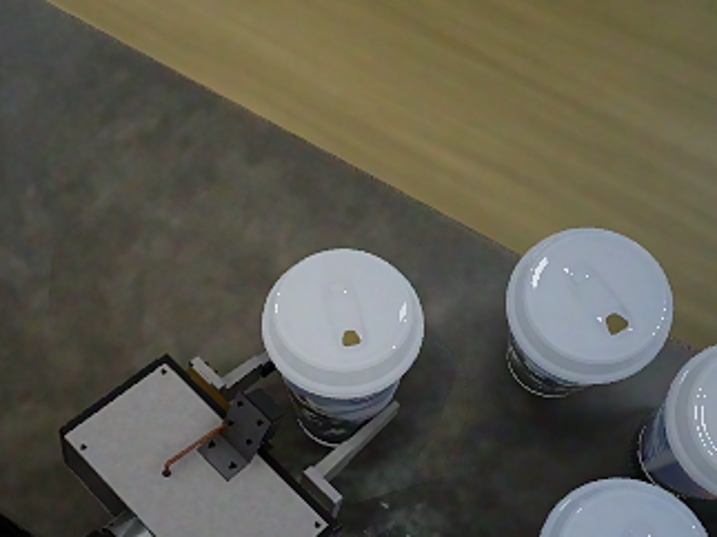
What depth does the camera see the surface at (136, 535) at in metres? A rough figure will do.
About 0.55 m

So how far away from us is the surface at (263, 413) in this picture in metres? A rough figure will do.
About 0.57 m

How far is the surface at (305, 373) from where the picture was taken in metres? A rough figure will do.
About 0.56 m

